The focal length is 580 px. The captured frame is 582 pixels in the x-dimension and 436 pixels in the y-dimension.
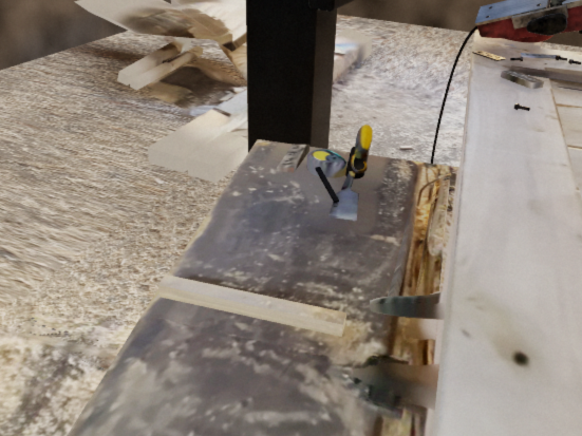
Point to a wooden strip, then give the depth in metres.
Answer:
(192,288), 0.803 metres

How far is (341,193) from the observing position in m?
1.038

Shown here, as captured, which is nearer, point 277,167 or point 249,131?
point 277,167

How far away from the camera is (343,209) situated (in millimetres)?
999

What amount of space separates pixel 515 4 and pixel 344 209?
672 mm

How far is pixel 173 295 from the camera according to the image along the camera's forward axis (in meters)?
0.811

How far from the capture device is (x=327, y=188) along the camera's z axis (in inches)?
40.48

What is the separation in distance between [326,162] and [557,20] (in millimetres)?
591

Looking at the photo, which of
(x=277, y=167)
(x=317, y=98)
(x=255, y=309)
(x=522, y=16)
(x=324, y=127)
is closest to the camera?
(x=255, y=309)

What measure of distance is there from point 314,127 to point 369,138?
1.177 ft

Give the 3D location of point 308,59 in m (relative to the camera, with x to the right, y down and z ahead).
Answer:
(0.042, -0.366, 1.349)

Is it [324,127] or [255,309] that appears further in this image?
[324,127]

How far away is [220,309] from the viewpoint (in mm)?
803

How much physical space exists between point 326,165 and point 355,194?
0.080 meters

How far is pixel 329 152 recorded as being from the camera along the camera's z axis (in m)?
1.098

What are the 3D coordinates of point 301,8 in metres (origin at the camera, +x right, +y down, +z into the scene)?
(0.024, -0.464, 1.300)

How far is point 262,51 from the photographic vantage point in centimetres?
139.1

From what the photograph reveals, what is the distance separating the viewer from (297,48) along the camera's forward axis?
134.7 cm
